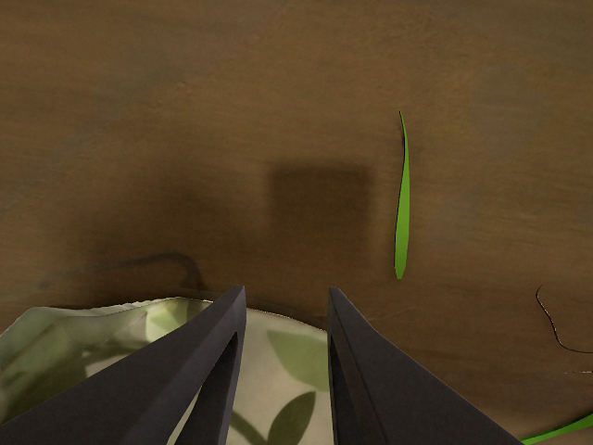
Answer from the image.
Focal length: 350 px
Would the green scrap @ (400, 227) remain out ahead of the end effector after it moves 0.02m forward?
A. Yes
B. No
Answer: A
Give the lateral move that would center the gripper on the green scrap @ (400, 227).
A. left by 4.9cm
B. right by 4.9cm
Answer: B
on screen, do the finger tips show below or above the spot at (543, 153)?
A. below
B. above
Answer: A
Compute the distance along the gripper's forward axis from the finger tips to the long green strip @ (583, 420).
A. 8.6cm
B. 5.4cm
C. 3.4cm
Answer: B
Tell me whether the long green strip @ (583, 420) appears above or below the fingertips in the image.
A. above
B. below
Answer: B
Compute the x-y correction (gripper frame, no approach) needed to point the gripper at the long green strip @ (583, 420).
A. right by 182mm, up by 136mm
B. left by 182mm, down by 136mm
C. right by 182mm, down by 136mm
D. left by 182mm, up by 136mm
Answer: C
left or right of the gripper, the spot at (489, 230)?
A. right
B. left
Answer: A
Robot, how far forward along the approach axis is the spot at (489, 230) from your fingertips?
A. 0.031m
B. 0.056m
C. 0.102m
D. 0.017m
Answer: B
